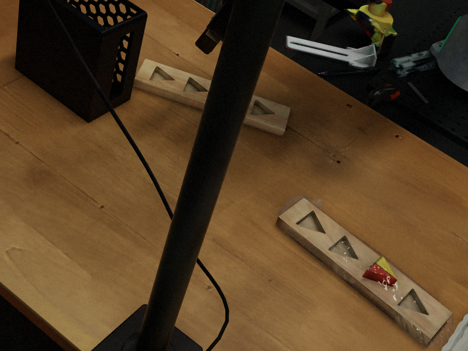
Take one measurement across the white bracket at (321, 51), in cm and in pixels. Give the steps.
True size ≈ 16.5 cm
Edge pixels: (285, 49), (376, 55)
Size in the image = √((376 - 285)² + (55 - 49)²) = 91 px
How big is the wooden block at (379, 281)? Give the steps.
True size ≈ 23.4 cm
Edge pixels: (286, 201), (447, 339)
Size in the image = √((447 - 286)² + (339 - 201)²) = 212 px
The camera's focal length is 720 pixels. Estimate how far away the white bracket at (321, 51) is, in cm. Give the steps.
Depth = focal length × true size / size in the image = 720 × 16.5 / 91 = 130.5 cm
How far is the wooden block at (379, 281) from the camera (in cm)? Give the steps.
Depth = focal length × true size / size in the image = 720 × 23.4 / 212 = 79.5 cm
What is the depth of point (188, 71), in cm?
103.4
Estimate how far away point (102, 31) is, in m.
0.817
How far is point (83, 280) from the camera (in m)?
0.735
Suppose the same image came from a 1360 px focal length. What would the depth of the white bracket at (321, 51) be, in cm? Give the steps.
Depth = focal length × true size / size in the image = 1360 × 16.5 / 91 = 246.6 cm
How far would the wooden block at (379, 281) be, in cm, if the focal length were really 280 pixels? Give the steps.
Depth = focal length × true size / size in the image = 280 × 23.4 / 212 = 30.9 cm
